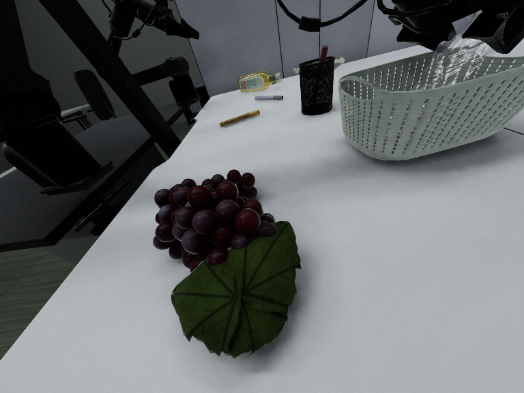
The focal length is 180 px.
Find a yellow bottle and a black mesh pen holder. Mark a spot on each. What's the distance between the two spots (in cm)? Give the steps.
Yellow bottle: at (250, 82), depth ≈ 81.4 cm
Black mesh pen holder: at (321, 72), depth ≈ 39.7 cm
Difference across the image ≈ 31.1 cm
Depth difference = 81.4 - 39.7 = 41.7 cm
Straight-line distance = sqrt(difference across the image^2 + depth difference^2) = sqrt(31.1^2 + 41.7^2) = 52.0 cm
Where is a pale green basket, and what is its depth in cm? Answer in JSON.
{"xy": [458, 128], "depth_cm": 21.2}
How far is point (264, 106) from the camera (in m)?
0.625
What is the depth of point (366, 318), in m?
0.130
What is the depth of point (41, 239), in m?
0.295
